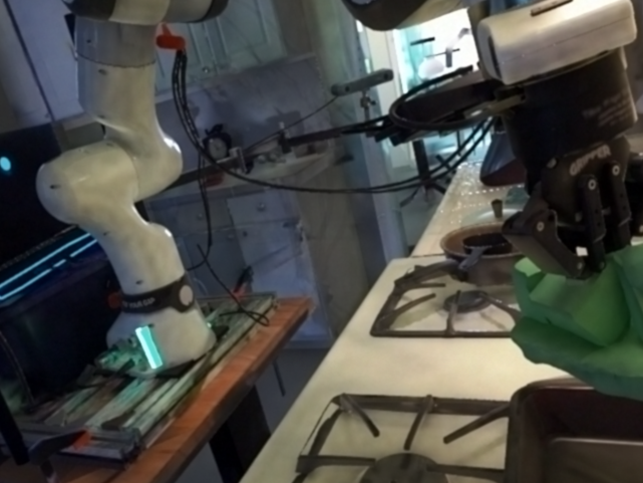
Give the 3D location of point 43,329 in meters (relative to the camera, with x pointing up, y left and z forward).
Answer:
(-0.171, 0.536, 1.011)

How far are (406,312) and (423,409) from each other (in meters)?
0.30

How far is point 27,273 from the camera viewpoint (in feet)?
3.31

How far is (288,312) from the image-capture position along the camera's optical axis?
1128 millimetres

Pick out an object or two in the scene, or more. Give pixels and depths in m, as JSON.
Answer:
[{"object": "green cloth", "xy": [617, 334], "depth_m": 0.381}]

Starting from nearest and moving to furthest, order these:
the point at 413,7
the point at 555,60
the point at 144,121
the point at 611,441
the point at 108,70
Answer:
the point at 555,60, the point at 413,7, the point at 611,441, the point at 108,70, the point at 144,121

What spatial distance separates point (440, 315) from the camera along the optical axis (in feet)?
2.74

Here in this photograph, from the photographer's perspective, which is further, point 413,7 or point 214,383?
point 214,383

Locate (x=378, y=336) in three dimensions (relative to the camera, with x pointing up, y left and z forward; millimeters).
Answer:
(-138, -81, 777)

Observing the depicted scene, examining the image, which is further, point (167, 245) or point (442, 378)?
point (167, 245)

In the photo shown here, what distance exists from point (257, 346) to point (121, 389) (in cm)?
26.0

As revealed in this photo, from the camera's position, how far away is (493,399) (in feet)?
1.94

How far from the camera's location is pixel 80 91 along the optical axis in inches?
30.08

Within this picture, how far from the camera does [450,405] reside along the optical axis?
0.59m

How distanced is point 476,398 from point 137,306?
56.1 centimetres

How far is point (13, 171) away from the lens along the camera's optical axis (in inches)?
42.54

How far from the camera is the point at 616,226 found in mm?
382

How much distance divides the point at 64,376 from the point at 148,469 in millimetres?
429
